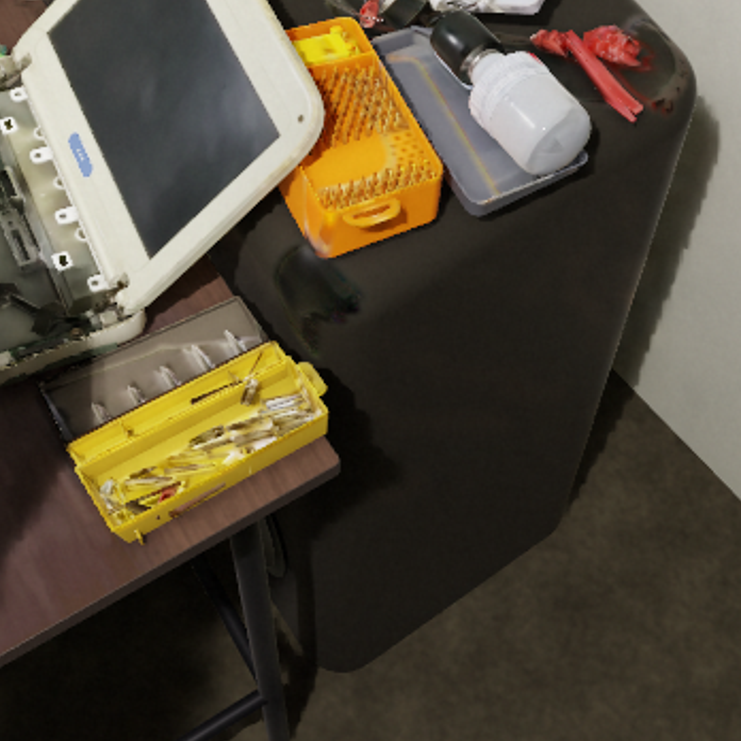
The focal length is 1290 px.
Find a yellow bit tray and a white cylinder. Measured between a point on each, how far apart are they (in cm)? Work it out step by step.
Yellow bit tray: pixel (158, 422), depth ≈ 83.7 cm
White cylinder: pixel (541, 107), depth ≈ 84.3 cm
Offset across the image ≈ 32.4 cm
Depth offset = 84.3 − 83.7 = 0.6 cm
Straight-line distance = √(offset across the image² + depth offset²) = √(32.4² + 0.6²) = 32.4 cm
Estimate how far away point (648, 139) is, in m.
0.959
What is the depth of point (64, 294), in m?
0.871
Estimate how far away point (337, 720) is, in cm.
146.5
